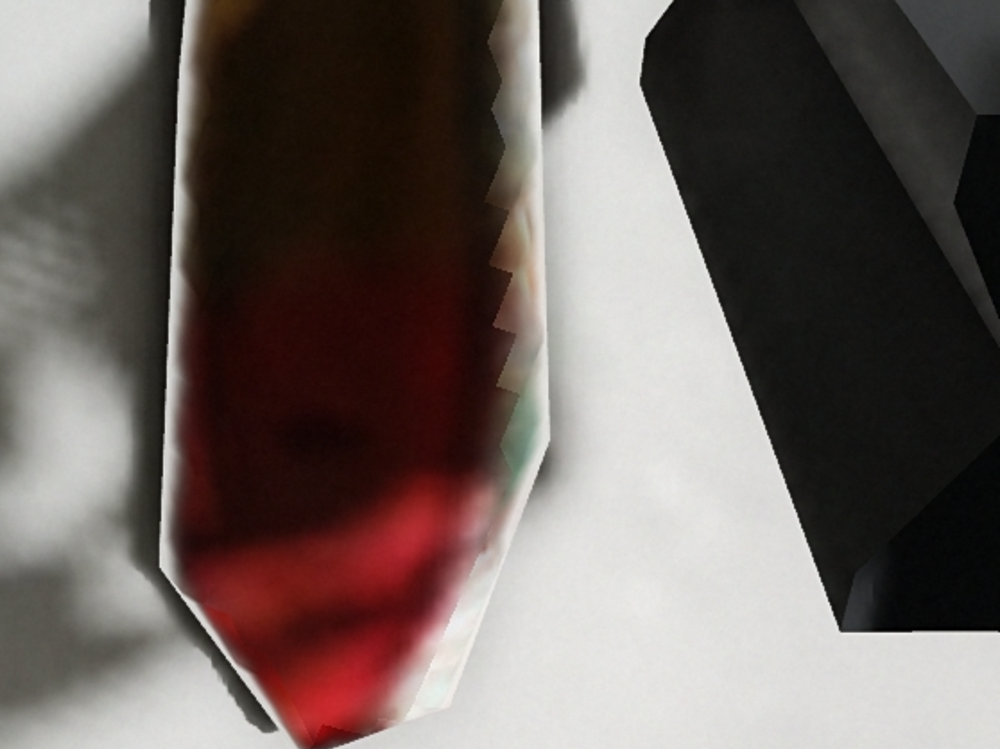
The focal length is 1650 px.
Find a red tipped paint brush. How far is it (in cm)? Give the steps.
Pixel: (341, 359)
Opposite edges: (167, 379), (547, 379)
Size in the image = 547 - 167 = 380 px
Actual size ≈ 2.8 cm
Distance = focal length * actual size / size in the image = 1650 * 2.8 / 380 = 12.2 cm
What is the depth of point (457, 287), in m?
0.12
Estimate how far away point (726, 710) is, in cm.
14.1
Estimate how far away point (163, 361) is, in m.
0.13
